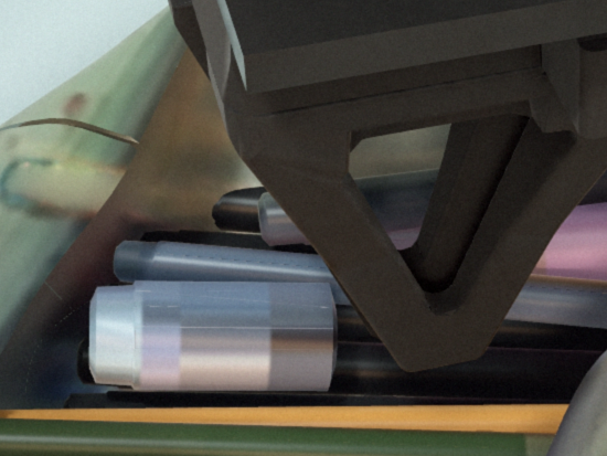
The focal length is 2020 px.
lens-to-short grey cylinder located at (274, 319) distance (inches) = 14
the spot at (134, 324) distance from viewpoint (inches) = 14
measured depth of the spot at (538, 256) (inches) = 13
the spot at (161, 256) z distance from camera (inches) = 15
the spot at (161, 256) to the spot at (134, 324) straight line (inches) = 1
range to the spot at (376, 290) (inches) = 13
